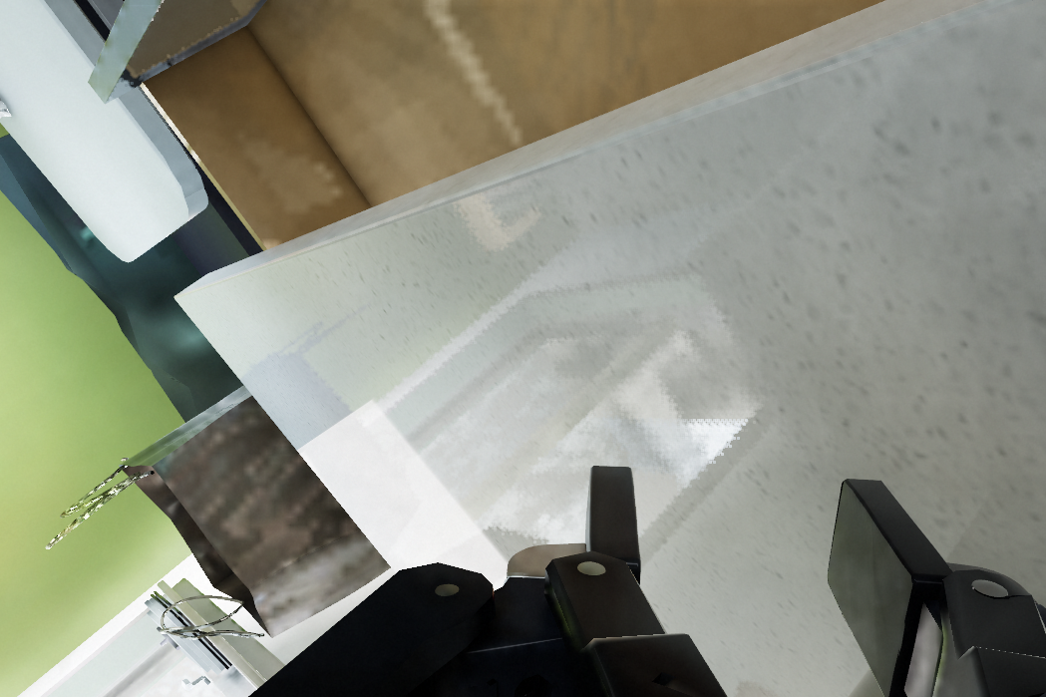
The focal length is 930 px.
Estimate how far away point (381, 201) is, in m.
0.815
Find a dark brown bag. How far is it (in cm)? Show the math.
Position in the image: (287, 563)
Edges: (135, 454), (279, 634)
Span in pixels = sqrt((279 - 135)^2 + (634 - 454)^2) = 231 px
Real span ≈ 25.5 cm
Depth = focal length * real span / span in pixels = 930 * 25.5 / 231 = 102.7 cm
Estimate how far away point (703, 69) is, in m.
0.464
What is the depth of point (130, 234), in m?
1.603
